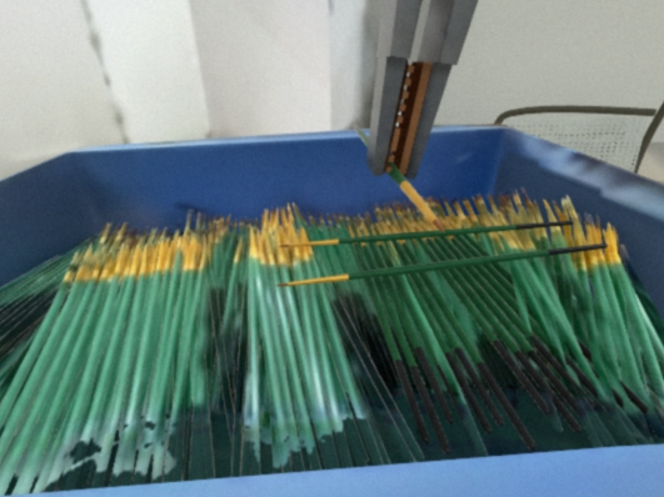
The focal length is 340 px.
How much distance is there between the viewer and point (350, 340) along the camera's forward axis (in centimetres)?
14.9

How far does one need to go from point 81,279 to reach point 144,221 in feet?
0.472

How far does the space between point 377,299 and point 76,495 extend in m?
0.141

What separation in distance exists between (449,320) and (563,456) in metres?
0.099

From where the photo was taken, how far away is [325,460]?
102 mm

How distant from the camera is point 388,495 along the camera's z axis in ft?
0.205

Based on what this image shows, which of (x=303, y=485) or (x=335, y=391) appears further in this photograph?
(x=335, y=391)

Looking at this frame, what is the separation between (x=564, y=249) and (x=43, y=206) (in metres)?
0.358

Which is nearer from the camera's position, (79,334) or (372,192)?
(79,334)

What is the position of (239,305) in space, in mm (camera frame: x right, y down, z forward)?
(-52, 32, 192)

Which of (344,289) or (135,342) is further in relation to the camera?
(344,289)

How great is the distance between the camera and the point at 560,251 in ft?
0.617

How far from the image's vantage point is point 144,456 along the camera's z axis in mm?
110

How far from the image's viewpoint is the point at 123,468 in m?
0.106

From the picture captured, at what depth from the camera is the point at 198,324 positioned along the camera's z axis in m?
0.165

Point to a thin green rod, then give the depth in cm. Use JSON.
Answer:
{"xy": [405, 346], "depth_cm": 15.1}

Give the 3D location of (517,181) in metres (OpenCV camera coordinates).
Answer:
(0.162, -0.059, 0.309)

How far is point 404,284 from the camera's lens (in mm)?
193
